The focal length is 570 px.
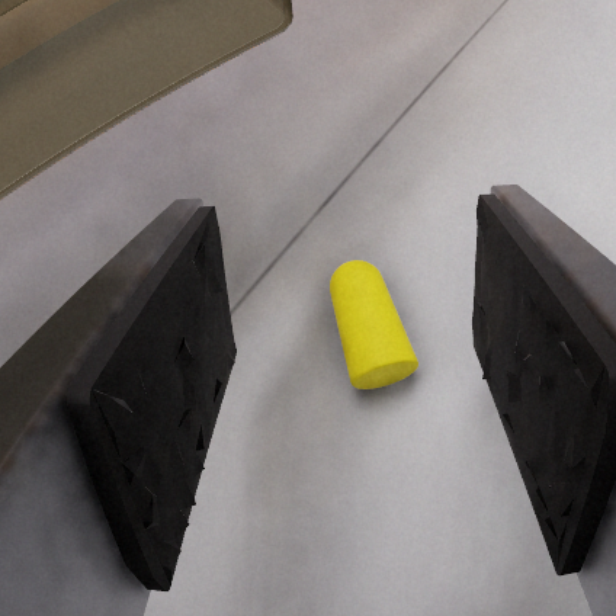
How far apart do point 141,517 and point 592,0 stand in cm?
18.1

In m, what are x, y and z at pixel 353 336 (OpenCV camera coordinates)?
(0.008, 0.005, 0.102)

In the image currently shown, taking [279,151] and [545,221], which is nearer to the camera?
[545,221]

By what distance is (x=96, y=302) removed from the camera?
0.049 meters

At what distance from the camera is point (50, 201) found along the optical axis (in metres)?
0.133

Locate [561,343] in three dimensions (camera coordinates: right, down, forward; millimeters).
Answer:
(20, 3, 43)

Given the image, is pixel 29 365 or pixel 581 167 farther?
pixel 581 167

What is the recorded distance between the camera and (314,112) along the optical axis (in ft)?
0.443

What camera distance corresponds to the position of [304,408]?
10.8 centimetres

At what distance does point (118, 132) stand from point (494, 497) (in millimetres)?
122

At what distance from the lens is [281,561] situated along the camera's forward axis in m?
0.098

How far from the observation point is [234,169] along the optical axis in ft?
0.429

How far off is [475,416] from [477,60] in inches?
3.69

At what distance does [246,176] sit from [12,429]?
0.104 m

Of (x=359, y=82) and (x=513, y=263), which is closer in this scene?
(x=513, y=263)

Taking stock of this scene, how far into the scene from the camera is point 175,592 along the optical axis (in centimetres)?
9.7

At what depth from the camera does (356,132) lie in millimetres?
131
